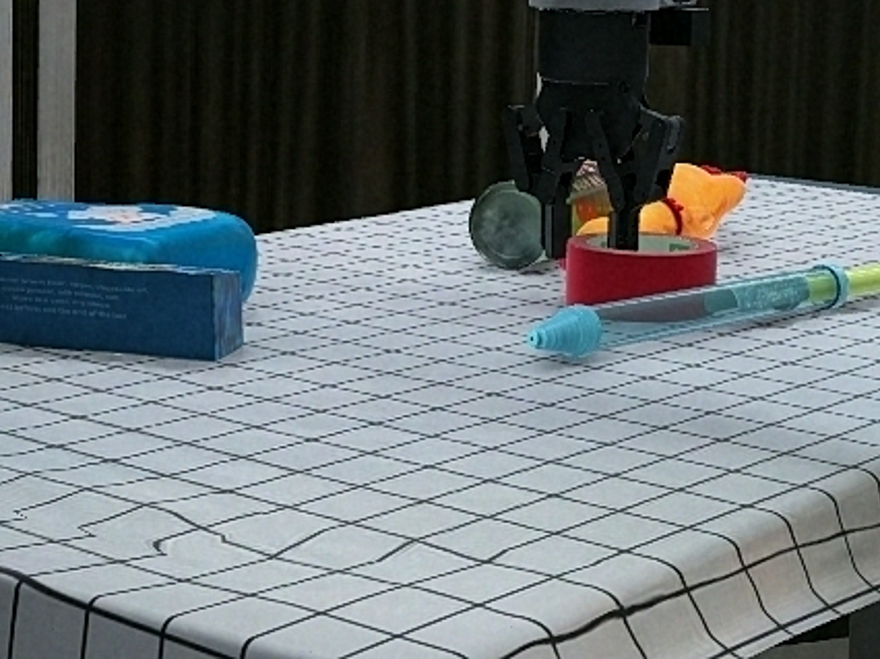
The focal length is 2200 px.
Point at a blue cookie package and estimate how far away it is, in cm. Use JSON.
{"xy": [155, 329], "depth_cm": 126.2}
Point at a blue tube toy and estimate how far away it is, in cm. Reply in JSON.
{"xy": [610, 329], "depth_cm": 131.5}
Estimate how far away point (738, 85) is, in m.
2.35
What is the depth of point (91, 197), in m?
2.25
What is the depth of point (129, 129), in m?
2.24
